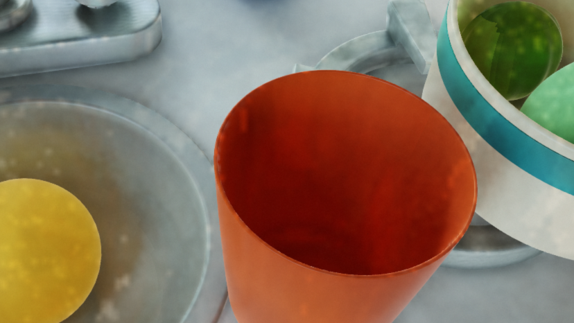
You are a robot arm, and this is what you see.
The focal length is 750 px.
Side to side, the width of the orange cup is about 7.6cm.
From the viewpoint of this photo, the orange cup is 28.4cm away.
